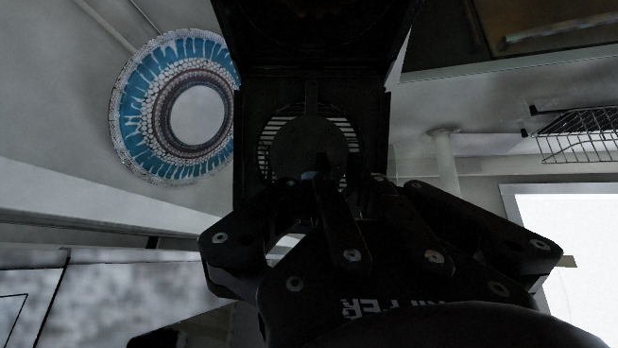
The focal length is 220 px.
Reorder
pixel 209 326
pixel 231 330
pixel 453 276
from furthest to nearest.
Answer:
pixel 231 330, pixel 209 326, pixel 453 276

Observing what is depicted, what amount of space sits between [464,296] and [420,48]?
2.953 ft

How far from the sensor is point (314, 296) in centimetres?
6.6

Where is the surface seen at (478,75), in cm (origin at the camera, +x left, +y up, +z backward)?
(-50.1, 30.0, -70.0)

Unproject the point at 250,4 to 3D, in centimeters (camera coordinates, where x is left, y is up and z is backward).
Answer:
(5.5, 15.6, -19.4)

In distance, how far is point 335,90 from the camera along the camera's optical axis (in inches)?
9.62

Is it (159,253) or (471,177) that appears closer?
(159,253)

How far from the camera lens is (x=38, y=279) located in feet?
0.313

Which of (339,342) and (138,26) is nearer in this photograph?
(339,342)

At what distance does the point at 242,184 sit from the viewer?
0.249m

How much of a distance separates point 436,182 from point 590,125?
555 mm

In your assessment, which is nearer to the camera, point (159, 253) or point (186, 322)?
point (159, 253)

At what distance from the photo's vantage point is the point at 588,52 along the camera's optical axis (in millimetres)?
649

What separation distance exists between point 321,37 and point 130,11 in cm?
54.8

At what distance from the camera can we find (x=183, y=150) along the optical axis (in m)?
0.604

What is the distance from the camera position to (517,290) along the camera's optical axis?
0.074 m

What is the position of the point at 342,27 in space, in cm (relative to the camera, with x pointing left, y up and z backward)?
(-3.2, 14.9, -22.3)

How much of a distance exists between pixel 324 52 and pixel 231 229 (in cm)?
22.4

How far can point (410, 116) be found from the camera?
0.912m

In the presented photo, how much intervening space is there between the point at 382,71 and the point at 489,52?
736 mm

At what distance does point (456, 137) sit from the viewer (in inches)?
40.43

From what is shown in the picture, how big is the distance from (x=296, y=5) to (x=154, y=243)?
1.729 feet

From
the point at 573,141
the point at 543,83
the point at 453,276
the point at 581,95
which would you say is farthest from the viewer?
the point at 573,141
